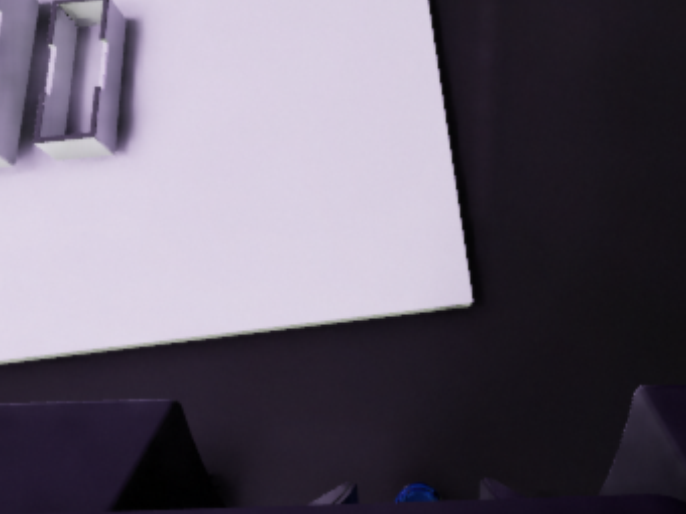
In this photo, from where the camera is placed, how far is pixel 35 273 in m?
0.202

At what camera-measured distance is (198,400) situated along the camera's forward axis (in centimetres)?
19.2

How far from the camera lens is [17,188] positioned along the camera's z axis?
211 mm

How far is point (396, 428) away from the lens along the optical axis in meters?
0.182

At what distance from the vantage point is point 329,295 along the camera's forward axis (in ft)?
0.618

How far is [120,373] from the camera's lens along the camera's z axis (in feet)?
0.647

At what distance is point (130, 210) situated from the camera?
20.4 centimetres

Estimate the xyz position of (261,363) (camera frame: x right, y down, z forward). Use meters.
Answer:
(-0.022, 0.030, 0.192)

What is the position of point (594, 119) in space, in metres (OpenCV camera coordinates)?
(0.089, -0.048, 0.198)

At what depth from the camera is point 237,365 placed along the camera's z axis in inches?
7.60

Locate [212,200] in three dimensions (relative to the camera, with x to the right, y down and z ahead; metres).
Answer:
(-0.039, -0.020, 0.201)

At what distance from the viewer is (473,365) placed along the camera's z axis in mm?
183
